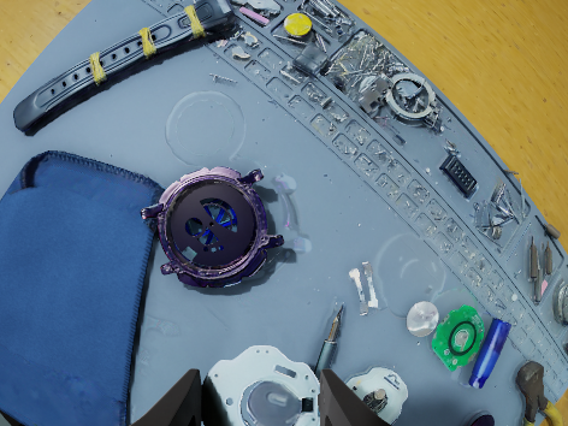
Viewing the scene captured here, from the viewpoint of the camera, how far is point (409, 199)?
0.175 m

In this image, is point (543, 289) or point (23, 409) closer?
point (23, 409)

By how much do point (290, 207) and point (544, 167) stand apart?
172 millimetres

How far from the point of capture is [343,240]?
17.1cm

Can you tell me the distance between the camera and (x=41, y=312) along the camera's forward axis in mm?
152

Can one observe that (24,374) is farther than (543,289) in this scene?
No

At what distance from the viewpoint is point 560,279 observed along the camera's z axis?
18.3 centimetres

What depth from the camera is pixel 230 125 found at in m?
0.168

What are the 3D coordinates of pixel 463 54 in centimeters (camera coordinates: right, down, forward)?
(11.2, -9.9, 18.3)

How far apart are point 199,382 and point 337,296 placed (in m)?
0.092

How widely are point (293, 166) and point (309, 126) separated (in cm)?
2.2

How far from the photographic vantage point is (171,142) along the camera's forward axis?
16.6 centimetres

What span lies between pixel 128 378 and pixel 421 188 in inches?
7.26

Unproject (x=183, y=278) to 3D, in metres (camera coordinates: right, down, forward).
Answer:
(-0.045, 0.029, 0.150)

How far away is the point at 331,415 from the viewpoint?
81mm

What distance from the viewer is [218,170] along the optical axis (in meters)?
0.153
